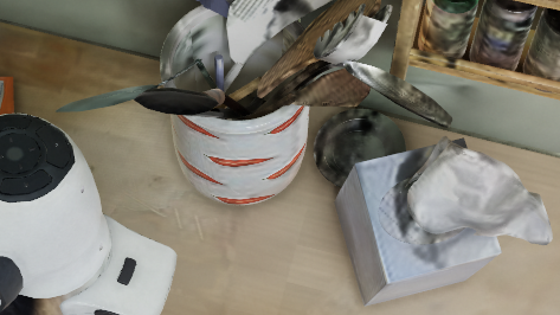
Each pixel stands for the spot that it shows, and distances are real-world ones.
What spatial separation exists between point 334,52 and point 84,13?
38.8 centimetres

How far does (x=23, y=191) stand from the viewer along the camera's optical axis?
74.6 cm

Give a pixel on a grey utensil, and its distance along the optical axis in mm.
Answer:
(117, 94), 1020 mm

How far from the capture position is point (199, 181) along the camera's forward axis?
1183 mm

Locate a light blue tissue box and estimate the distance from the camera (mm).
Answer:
[437,237], 1050 mm

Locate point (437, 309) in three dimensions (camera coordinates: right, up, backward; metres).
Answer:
(0.153, -0.148, -1.166)

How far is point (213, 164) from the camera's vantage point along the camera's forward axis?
44.51 inches

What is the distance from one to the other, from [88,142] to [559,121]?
48.3cm

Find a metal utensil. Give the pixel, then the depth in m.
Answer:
(423, 101), 0.967 m

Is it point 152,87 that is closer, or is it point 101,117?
point 152,87

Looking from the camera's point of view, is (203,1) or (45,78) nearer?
(203,1)

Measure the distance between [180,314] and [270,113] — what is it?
0.226m

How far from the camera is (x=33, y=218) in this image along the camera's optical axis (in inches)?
29.79

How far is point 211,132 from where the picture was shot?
1074 millimetres

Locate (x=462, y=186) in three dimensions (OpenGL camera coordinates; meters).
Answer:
(0.153, -0.024, -1.002)

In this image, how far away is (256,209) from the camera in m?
1.212

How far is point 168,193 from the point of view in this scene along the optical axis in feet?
3.997

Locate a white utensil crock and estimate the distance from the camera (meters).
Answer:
[257,146], 1.095 meters

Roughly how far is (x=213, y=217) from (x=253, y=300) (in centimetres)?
9.8

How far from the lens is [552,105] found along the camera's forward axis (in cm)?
117.7

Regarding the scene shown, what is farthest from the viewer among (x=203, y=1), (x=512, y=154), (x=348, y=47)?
(x=512, y=154)

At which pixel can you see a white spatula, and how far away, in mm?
[272,7], 1096 mm
